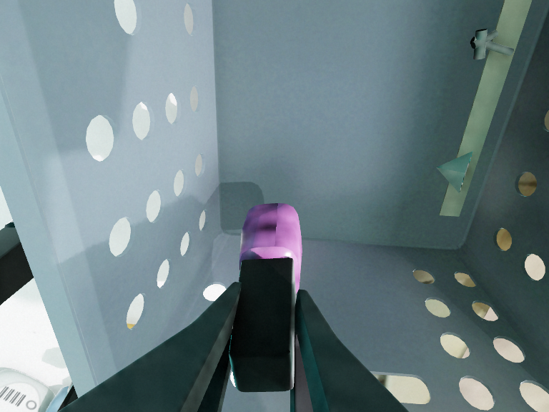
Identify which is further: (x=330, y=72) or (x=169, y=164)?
(x=330, y=72)

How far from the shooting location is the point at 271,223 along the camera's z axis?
0.14 metres

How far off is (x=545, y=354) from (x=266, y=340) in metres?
0.13

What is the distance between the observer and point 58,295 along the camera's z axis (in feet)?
0.28

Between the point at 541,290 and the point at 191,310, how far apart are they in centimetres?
15.6

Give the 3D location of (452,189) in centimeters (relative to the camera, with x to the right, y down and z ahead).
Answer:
(9.6, -0.9, 17.7)

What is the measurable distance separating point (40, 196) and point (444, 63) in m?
0.17

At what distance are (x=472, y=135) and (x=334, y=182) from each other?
7.2 cm

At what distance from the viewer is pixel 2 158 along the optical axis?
0.07 m

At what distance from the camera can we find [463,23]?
5.65 inches

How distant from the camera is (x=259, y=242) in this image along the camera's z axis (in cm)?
12.5

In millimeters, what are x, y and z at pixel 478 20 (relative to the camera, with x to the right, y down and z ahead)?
(89, -81, 143)

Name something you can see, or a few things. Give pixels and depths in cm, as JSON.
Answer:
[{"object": "purple nail polish bottle", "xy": [273, 231], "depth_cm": 13.0}, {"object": "crossing grey cylinders", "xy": [482, 43], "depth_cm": 14.2}]

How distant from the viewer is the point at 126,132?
99 mm

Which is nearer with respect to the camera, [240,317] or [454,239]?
[240,317]

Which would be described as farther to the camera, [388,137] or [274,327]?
[388,137]

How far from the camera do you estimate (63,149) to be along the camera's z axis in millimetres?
78

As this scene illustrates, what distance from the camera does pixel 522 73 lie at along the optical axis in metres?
0.15
